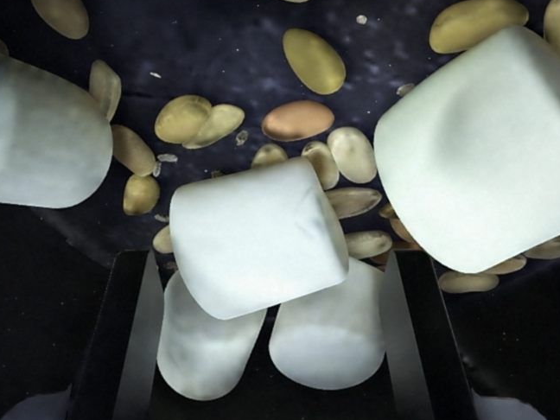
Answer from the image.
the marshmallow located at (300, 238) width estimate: 34 mm
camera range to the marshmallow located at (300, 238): 90 mm
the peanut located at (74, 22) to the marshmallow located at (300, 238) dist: 57 mm
